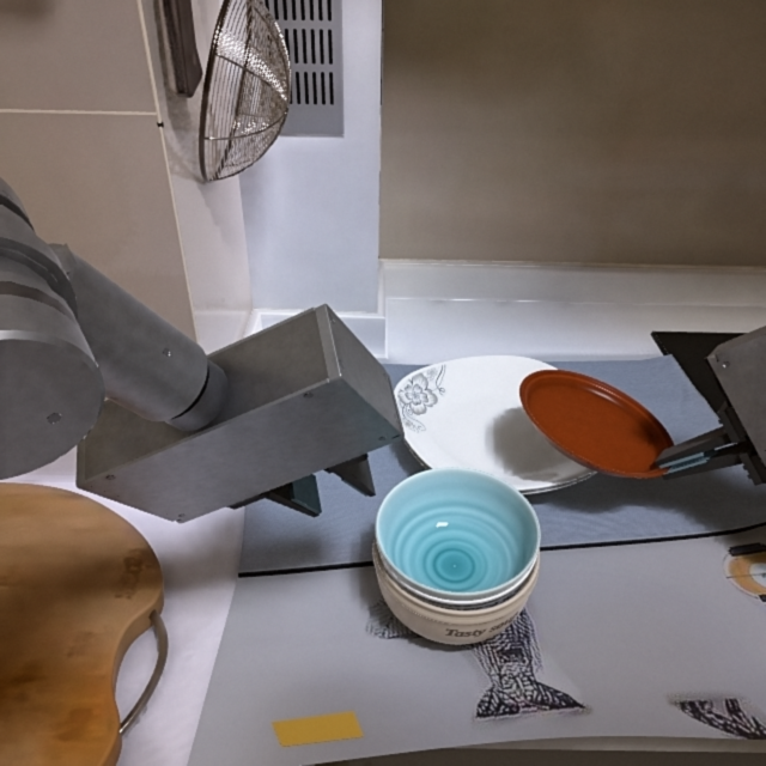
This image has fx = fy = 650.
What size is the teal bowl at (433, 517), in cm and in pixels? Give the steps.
Real span ≈ 12.0 cm
Edges: (375, 533), (540, 533)
Span in the image = 540 - 375 = 165 px
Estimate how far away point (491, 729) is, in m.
0.44
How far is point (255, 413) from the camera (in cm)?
30.6
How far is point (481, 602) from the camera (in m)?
0.44
